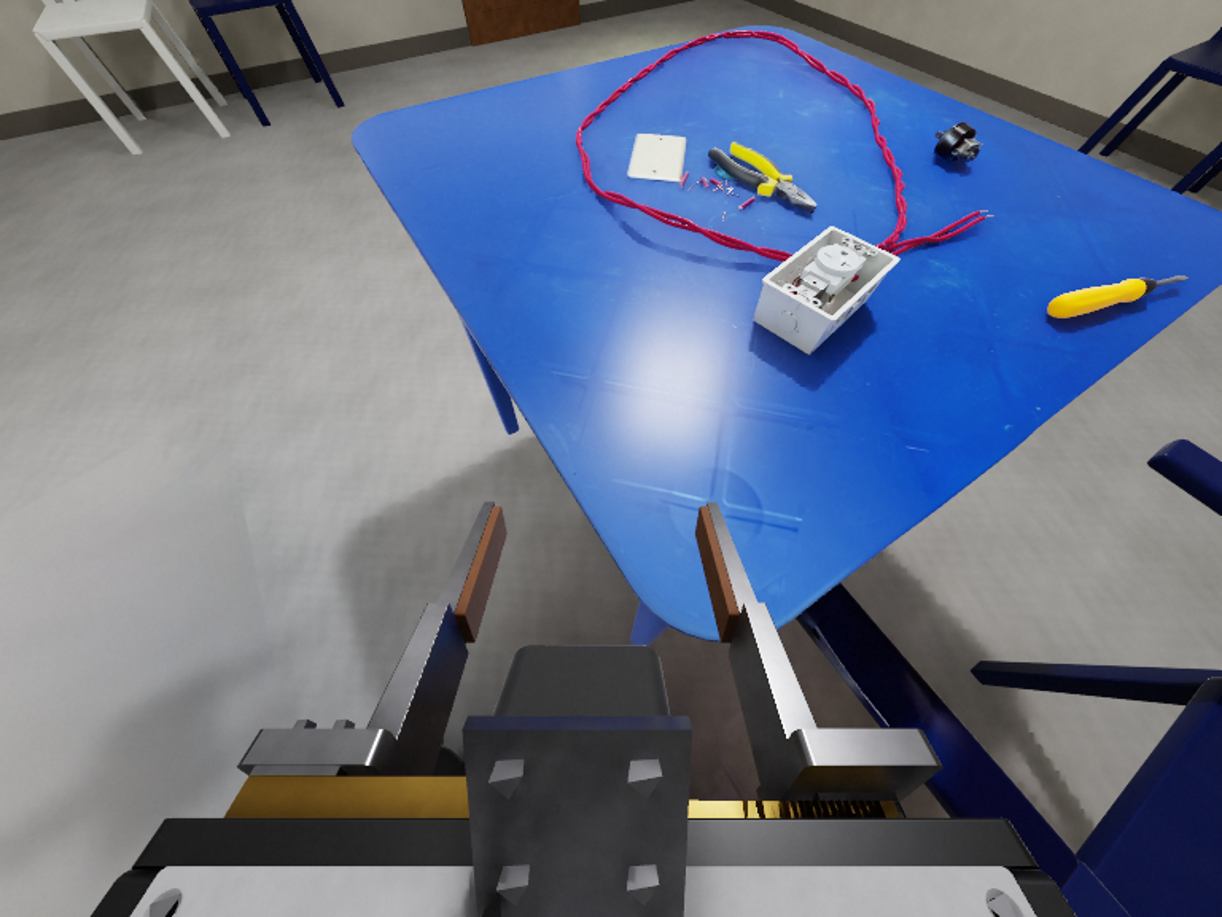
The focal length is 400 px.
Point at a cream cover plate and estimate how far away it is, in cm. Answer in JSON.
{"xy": [649, 145], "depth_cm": 53.0}
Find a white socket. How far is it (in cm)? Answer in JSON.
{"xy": [837, 258], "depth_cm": 33.5}
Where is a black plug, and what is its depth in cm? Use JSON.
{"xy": [960, 132], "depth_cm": 49.2}
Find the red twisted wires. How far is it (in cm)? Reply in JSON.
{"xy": [739, 34], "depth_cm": 72.5}
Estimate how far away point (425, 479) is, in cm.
112.4
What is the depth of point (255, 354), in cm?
135.2
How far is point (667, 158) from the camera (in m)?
0.51
